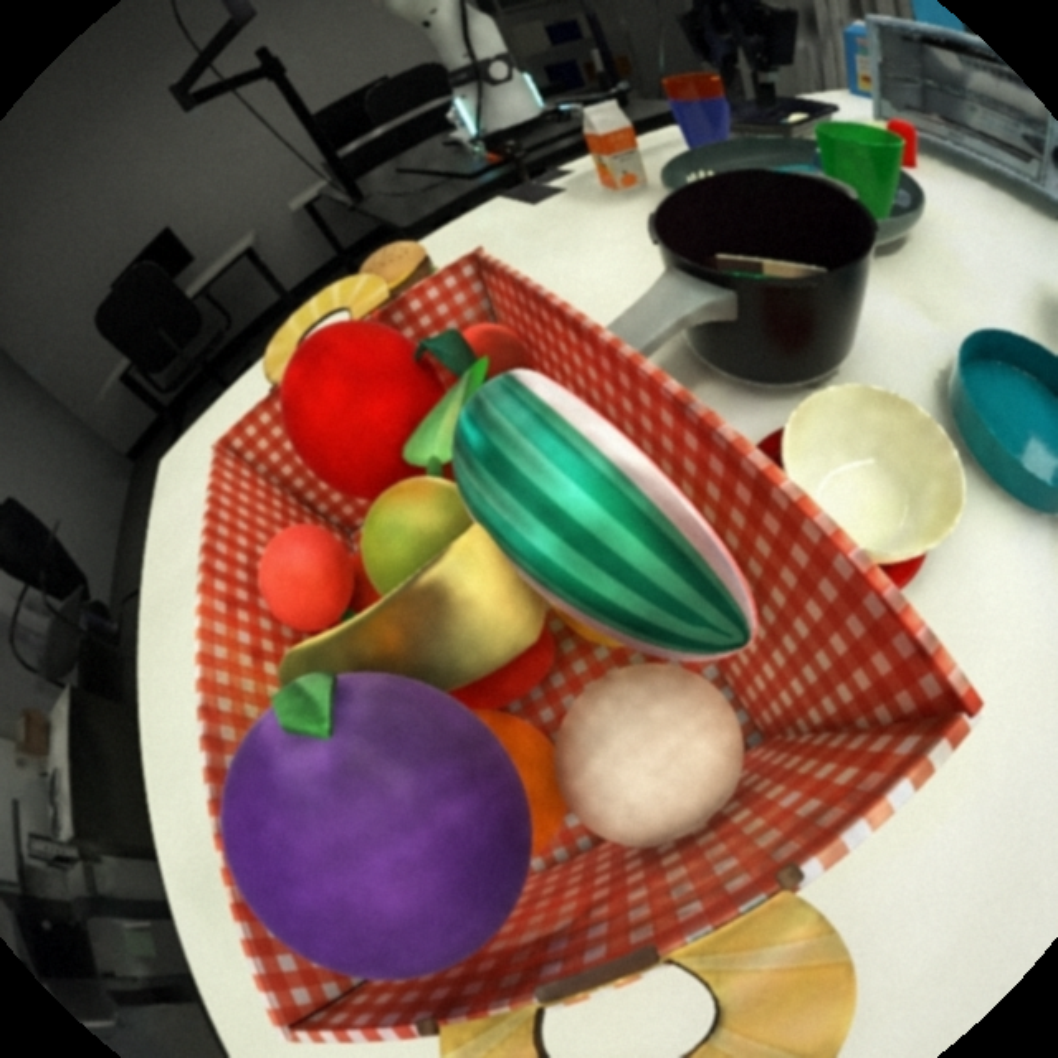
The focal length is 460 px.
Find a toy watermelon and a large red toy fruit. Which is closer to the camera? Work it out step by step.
Toy watermelon: at (552, 480), depth: about 9.7 cm
Large red toy fruit: at (386, 379), depth: about 15.9 cm
Comparison: 9.7 < 15.9
Answer: toy watermelon
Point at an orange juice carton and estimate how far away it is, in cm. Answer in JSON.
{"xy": [602, 136], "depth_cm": 33.9}
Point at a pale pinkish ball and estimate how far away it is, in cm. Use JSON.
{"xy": [657, 734], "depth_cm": 10.7}
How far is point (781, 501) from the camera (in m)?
0.09
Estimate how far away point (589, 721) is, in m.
0.12
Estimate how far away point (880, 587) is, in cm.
7.0
